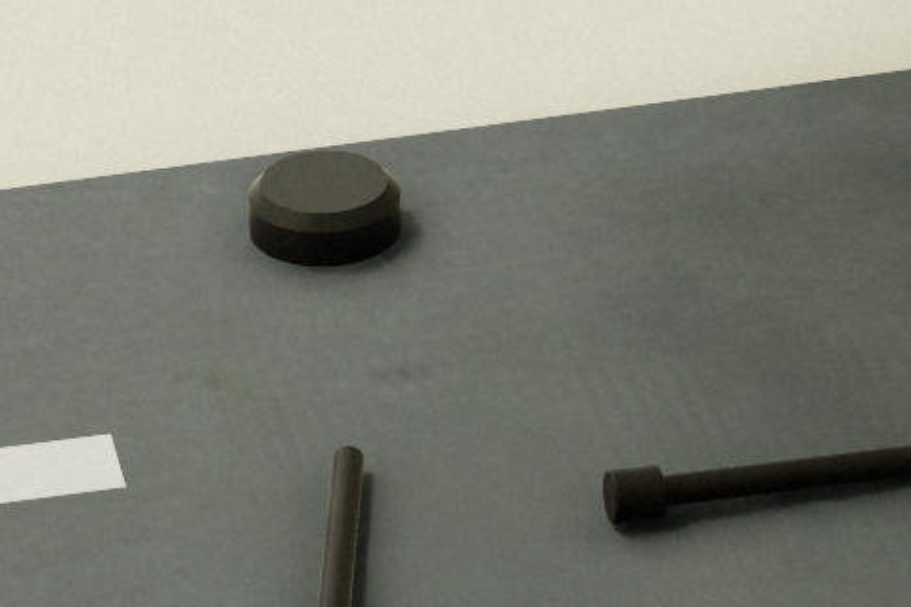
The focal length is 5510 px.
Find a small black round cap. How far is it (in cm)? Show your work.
Location: (322, 200)
Endpoints: (248, 208), (401, 208)
Span in the image = 401 − 248 = 153 px
True span ≈ 1.5 cm
Distance = focal length × true span / span in the image = 5510 × 1.5 / 153 = 54.0 cm
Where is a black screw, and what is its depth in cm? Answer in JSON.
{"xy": [630, 493], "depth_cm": 51.3}
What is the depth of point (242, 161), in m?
0.577
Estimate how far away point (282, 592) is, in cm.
50.6
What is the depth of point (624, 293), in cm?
55.3
